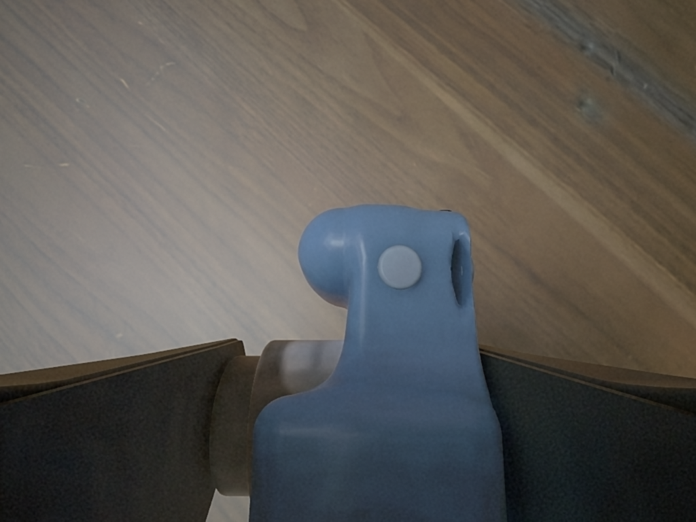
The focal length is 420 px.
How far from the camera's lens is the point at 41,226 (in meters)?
0.212

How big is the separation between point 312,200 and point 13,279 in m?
0.153

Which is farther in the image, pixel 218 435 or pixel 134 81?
pixel 134 81

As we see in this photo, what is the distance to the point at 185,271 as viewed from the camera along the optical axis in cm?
20.9

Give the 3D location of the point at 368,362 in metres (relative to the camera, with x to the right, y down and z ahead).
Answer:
(0.003, 0.016, 0.066)

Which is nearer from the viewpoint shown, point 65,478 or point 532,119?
point 65,478

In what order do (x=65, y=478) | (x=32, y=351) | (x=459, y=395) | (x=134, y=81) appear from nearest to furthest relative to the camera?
(x=65, y=478) < (x=459, y=395) < (x=32, y=351) < (x=134, y=81)

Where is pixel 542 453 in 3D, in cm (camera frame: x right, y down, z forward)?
(2.4, 2.4, 5.3)

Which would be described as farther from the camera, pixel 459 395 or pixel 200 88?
pixel 200 88

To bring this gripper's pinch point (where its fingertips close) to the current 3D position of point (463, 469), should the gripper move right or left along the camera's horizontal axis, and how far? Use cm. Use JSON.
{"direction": "right", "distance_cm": 1.8}

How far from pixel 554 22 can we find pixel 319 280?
0.237m

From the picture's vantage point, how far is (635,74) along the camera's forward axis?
0.744 ft

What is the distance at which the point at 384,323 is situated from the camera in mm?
69

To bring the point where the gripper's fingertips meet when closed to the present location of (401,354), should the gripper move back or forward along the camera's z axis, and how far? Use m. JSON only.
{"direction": "back", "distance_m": 0.037}

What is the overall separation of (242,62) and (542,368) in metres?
0.226

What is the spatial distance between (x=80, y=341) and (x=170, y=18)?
17.7cm

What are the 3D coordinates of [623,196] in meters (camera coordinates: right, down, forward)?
(0.142, -0.033, 0.217)

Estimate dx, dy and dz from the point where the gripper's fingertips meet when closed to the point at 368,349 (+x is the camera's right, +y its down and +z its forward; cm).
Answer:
(0.6, -0.9, -3.7)

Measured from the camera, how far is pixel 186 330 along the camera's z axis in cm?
20.5

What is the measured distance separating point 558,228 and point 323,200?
0.395 feet

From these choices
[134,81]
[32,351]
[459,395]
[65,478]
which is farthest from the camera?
[134,81]

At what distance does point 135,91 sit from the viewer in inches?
8.80

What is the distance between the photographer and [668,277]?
210 mm

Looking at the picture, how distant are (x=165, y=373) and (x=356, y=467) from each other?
30 millimetres

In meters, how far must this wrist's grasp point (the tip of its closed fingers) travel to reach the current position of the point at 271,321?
0.107

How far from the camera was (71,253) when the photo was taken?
21.1 cm

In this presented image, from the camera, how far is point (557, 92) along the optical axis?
225 mm
